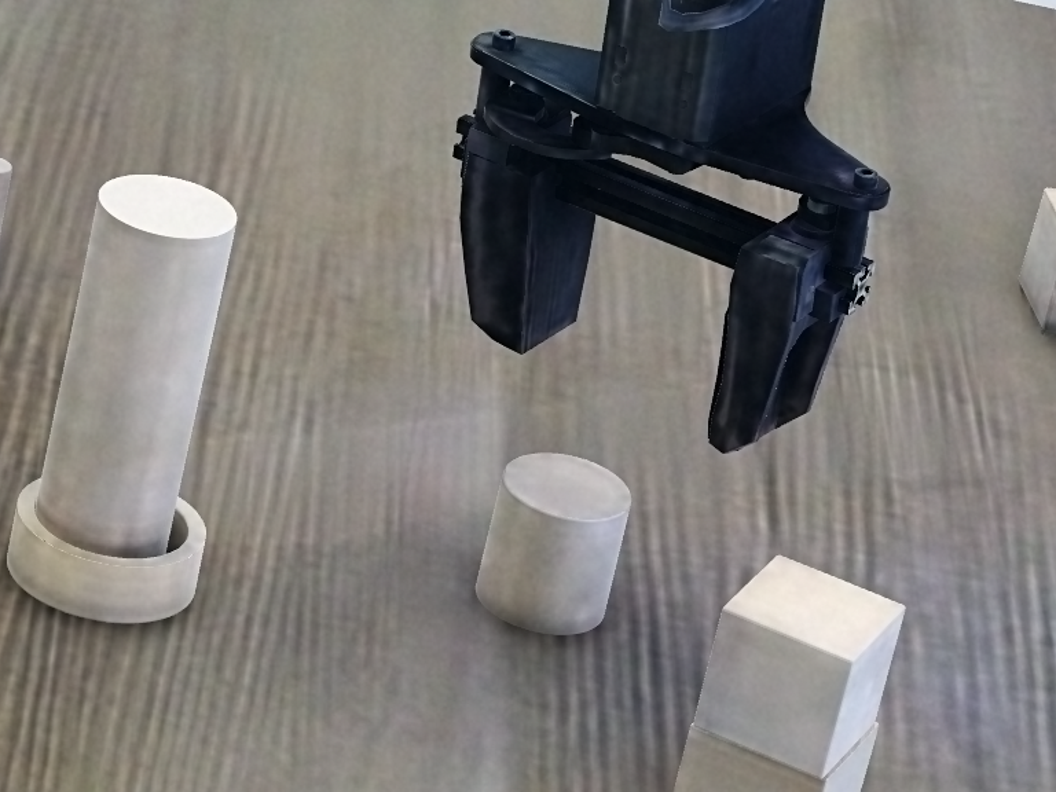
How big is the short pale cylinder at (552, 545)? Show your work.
Physical span ~ 4.0 cm
Endpoints: (532, 631), (574, 456)
Span in pixels = sqrt((574 - 532)**2 + (631 - 456)**2) = 180 px
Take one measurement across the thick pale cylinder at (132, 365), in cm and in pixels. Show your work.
Physical span ~ 2.9 cm
Endpoints: (67, 352), (203, 379)
Span in pixels = sqrt((203 - 67)**2 + (379 - 352)**2) = 139 px
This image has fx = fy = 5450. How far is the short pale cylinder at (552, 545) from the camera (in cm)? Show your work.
Distance from the camera = focal length * physical span / span in pixels = 5450 * 4.0 / 180 = 121.1 cm
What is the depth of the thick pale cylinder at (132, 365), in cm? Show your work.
Distance from the camera = focal length * physical span / span in pixels = 5450 * 2.9 / 139 = 113.7 cm
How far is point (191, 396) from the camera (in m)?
1.13
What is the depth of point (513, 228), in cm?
117.6
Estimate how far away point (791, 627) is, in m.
1.09
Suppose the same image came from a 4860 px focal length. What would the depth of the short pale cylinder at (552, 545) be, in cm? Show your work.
Distance from the camera = focal length * physical span / span in pixels = 4860 * 4.0 / 180 = 108.0 cm
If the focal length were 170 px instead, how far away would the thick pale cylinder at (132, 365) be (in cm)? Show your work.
Distance from the camera = focal length * physical span / span in pixels = 170 * 2.9 / 139 = 3.5 cm
